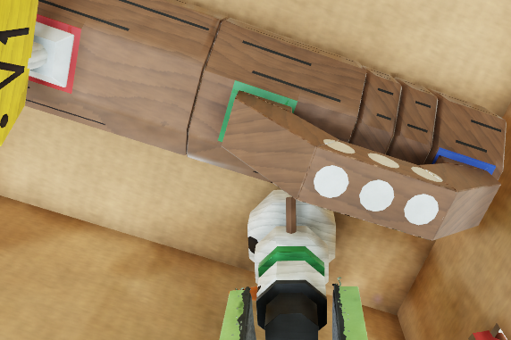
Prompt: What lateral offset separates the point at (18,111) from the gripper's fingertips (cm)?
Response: 8.0 centimetres left

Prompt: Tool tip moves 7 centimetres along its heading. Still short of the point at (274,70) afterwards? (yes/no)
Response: No

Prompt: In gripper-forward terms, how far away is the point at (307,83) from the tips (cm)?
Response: 3.0 centimetres

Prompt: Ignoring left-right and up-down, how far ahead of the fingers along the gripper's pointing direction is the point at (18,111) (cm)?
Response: 0.6 centimetres

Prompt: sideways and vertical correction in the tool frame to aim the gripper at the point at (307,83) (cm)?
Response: 0.4 centimetres right / 7.0 centimetres up

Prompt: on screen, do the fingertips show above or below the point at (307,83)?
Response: Below

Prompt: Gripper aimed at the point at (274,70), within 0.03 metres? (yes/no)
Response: No

